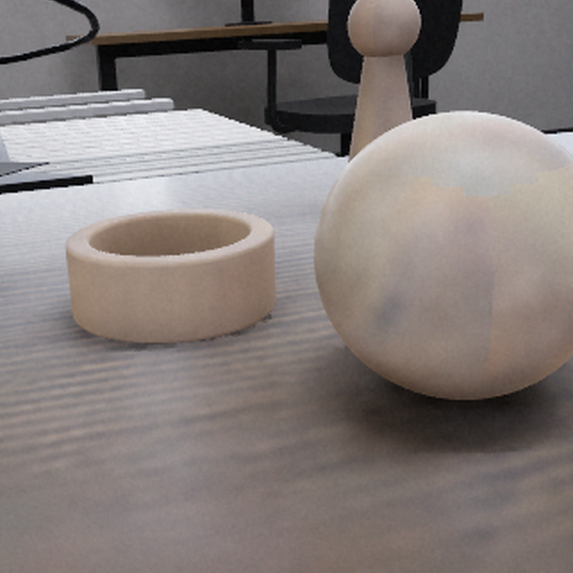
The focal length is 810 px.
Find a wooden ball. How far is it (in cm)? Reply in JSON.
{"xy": [445, 211], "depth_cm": 9.9}
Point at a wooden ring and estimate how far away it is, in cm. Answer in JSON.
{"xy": [191, 279], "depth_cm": 14.0}
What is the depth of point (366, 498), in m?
0.095
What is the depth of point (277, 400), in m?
0.120
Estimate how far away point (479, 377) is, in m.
0.104
